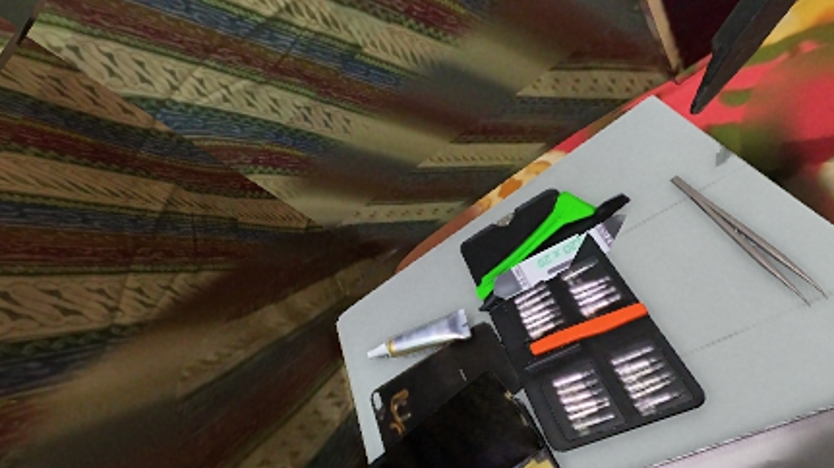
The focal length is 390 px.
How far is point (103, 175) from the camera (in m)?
0.334
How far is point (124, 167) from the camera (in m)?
0.359
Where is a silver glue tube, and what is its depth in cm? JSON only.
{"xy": [417, 335], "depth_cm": 37.5}
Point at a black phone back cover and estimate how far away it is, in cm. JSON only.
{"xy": [457, 366], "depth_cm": 35.3}
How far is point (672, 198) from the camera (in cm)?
30.0
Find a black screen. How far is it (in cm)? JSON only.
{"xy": [480, 443], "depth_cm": 30.9}
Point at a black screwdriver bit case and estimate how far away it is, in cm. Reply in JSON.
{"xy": [635, 356], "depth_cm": 26.8}
